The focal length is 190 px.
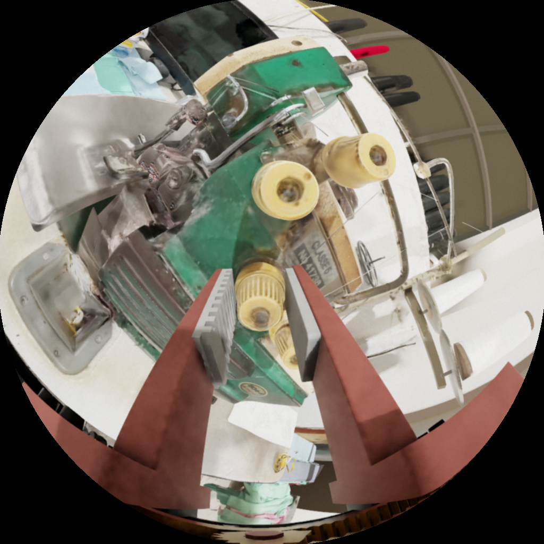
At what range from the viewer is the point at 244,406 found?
0.788 feet

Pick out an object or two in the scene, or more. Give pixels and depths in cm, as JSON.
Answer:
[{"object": "white thread cone", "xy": [473, 278], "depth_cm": 25.1}]

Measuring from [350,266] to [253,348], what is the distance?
0.294 ft

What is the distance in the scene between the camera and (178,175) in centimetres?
7.6

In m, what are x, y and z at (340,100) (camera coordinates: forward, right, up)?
(0.073, 0.040, 0.101)

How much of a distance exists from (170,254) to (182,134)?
12.4 cm

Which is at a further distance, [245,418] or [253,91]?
[245,418]

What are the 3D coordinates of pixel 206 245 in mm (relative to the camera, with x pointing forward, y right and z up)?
(105, -38, 15)

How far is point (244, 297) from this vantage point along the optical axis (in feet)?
0.238

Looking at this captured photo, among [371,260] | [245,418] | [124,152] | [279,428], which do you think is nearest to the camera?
[124,152]

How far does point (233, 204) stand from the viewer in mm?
96

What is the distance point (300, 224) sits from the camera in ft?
0.333

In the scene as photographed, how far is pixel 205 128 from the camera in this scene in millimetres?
93

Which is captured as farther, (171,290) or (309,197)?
(171,290)

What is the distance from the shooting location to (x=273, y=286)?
0.259 feet

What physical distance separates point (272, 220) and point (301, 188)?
0.051 m

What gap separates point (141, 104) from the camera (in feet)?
0.277

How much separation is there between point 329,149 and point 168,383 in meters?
0.088
